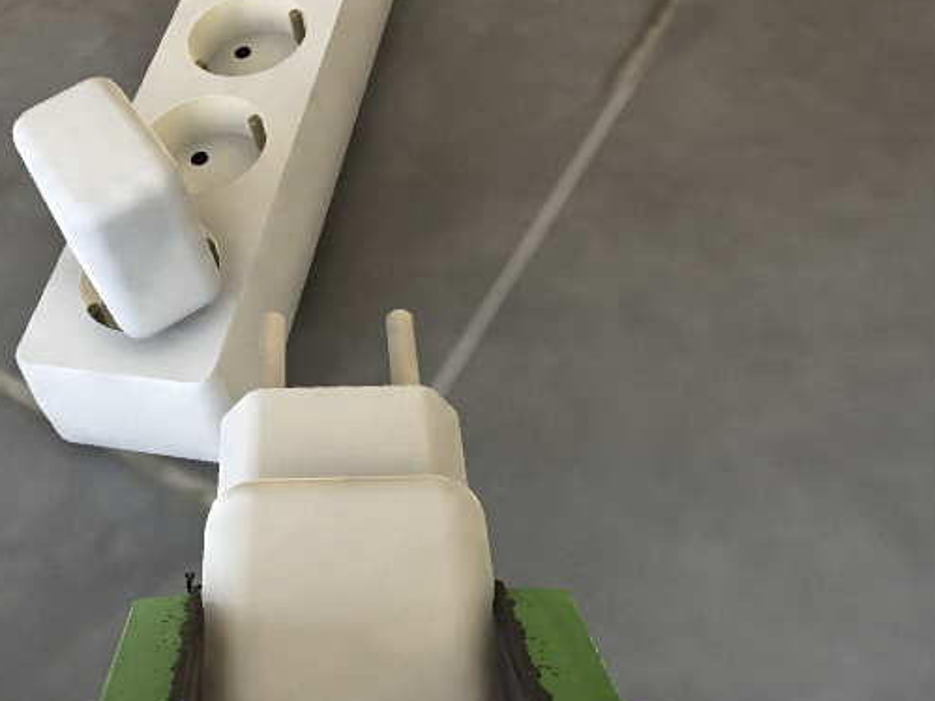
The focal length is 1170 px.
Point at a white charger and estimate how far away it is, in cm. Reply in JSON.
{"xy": [158, 257], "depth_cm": 26.0}
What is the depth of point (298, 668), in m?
0.119
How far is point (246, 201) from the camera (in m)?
0.302
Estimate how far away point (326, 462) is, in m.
0.142
